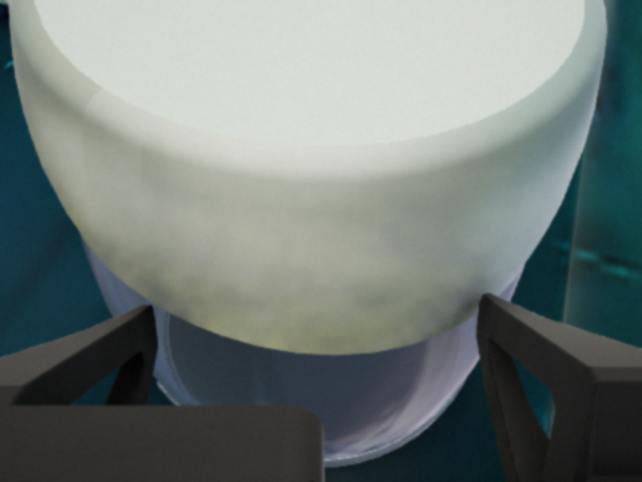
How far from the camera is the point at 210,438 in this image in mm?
112

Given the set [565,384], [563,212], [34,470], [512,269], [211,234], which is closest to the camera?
[34,470]

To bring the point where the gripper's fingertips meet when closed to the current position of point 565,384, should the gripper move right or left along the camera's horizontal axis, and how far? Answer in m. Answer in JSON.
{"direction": "right", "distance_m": 0.047}

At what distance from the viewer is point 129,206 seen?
158 mm

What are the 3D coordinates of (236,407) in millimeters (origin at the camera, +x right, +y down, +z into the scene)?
(-14, 27, 116)

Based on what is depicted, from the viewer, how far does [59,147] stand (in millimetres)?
164

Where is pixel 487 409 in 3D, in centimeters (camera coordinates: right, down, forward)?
(7.3, 7.3, 30.6)

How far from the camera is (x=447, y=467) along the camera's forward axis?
0.29 m

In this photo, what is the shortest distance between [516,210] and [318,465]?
3.34 inches

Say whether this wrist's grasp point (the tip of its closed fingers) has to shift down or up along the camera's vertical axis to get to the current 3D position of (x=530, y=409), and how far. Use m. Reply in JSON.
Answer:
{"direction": "down", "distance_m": 0.020}

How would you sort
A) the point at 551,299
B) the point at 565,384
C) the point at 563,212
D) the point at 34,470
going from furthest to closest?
the point at 563,212 > the point at 551,299 > the point at 565,384 > the point at 34,470

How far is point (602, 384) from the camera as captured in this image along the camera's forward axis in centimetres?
11.7

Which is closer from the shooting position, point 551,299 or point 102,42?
point 102,42

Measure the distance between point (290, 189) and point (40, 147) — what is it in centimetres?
7.3

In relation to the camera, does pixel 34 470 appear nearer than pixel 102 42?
Yes

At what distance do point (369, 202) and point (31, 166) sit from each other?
0.966 feet

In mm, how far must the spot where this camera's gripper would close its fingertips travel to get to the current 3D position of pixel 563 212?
227

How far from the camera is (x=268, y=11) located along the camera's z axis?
6.72 inches

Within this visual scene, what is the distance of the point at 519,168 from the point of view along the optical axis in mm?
156

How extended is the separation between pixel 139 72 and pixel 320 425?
0.09 metres

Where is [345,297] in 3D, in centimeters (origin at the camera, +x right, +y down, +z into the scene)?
(0.6, 1.3, 16.6)

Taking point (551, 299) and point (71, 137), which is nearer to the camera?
point (71, 137)

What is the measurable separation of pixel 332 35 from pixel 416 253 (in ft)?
0.18

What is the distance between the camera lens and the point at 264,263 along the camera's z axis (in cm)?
15.7

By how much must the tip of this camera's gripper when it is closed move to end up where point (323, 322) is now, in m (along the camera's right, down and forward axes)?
(0.002, -0.002, -0.024)

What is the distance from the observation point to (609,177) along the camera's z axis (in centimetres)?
38.9

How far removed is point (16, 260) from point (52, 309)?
3.7cm
